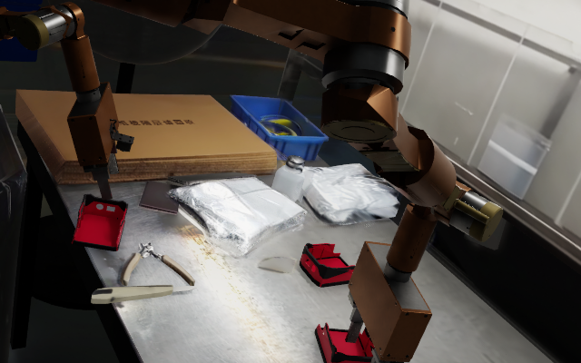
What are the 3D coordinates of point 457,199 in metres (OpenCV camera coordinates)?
(0.197, 0.021, 0.737)

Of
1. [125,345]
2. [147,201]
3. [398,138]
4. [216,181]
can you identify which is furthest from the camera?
[216,181]

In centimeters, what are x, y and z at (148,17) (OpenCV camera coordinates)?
(-9.5, -11.0, 41.8)

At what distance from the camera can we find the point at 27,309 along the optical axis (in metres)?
1.651

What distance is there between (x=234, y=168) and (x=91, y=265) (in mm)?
465

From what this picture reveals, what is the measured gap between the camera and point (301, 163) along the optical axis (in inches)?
52.44

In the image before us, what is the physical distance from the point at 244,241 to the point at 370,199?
358mm

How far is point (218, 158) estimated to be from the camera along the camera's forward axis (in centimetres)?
136.2

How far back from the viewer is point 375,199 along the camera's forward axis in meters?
1.394

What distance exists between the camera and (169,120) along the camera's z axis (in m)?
1.460

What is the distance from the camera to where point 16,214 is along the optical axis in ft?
3.960

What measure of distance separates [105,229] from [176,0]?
0.758m

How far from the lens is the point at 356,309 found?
92.2 cm

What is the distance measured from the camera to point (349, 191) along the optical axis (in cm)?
137.9

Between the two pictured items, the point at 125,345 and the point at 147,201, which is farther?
the point at 147,201

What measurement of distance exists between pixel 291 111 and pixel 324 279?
0.708 m

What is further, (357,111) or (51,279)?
(51,279)
